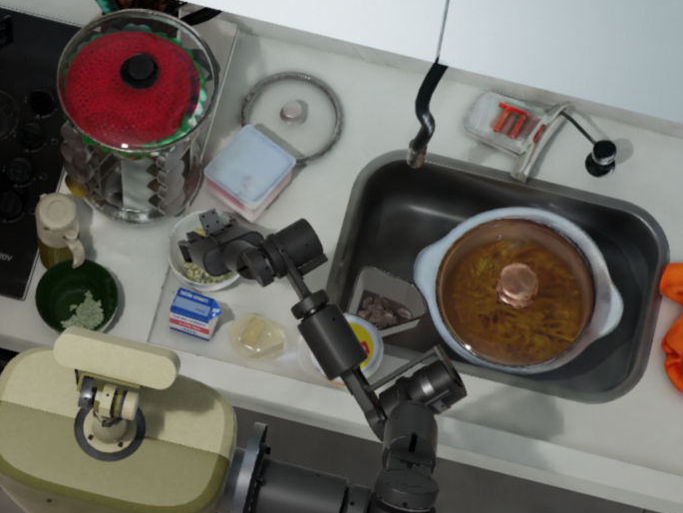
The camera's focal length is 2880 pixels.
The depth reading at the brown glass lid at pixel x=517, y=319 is 4.49 m.
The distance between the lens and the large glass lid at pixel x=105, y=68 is 4.24 m.
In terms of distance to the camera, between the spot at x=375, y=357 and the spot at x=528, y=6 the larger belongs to the spot at x=375, y=357.
